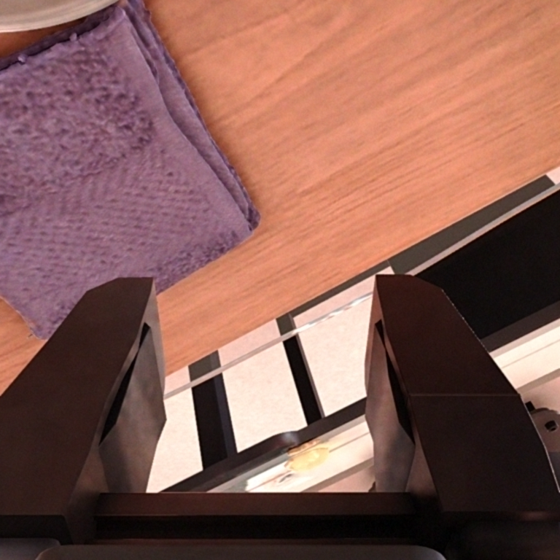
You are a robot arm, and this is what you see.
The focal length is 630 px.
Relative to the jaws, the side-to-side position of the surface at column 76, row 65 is 56 mm left.
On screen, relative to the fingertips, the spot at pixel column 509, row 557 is lower.
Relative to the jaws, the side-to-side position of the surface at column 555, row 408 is 177 mm right.
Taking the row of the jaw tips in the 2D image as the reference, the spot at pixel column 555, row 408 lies below it.
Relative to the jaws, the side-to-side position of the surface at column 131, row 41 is 39 mm left.
